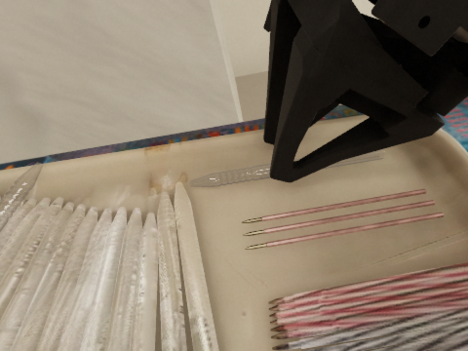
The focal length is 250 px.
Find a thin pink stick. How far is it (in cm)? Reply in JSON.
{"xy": [379, 225], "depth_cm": 13.3}
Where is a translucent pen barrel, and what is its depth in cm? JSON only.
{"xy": [169, 324], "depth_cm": 10.7}
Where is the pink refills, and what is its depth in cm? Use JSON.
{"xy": [326, 310], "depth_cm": 11.0}
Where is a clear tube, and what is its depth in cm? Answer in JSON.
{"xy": [254, 173], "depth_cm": 15.7}
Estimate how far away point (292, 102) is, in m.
0.09
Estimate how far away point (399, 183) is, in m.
0.15
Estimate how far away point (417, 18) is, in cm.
5.3
